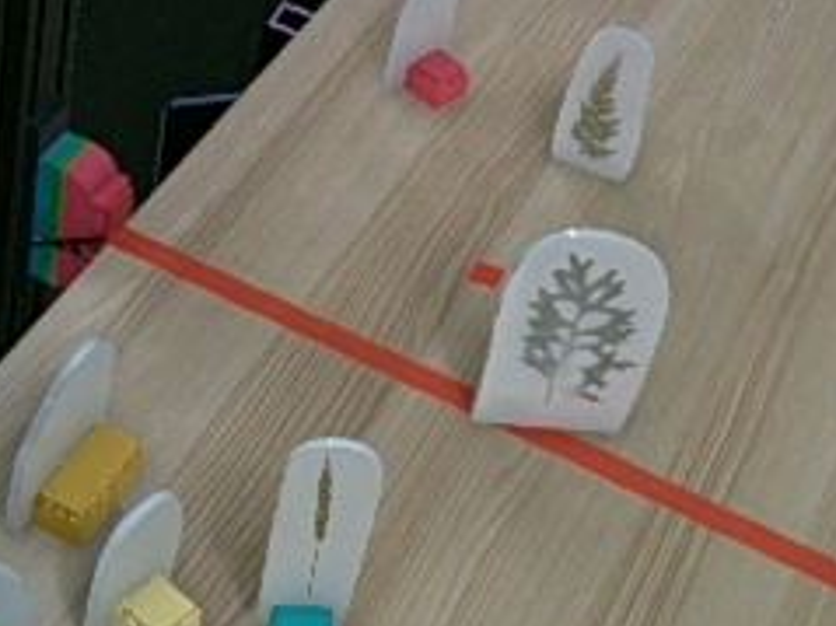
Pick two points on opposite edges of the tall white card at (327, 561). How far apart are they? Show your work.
True size ≈ 4.9 cm
Edge pixels: (270, 548), (360, 570)
Apparent size = √((360 − 270)² + (570 − 548)²) = 93 px
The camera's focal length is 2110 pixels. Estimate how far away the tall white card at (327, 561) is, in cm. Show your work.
Distance = focal length × true size ÷ apparent size = 2110 × 4.9 ÷ 93 = 111.2 cm
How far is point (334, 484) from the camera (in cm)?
102.5
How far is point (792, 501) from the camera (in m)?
1.228
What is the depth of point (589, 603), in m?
1.146
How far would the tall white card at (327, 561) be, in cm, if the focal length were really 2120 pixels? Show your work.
Distance = focal length × true size ÷ apparent size = 2120 × 4.9 ÷ 93 = 111.7 cm
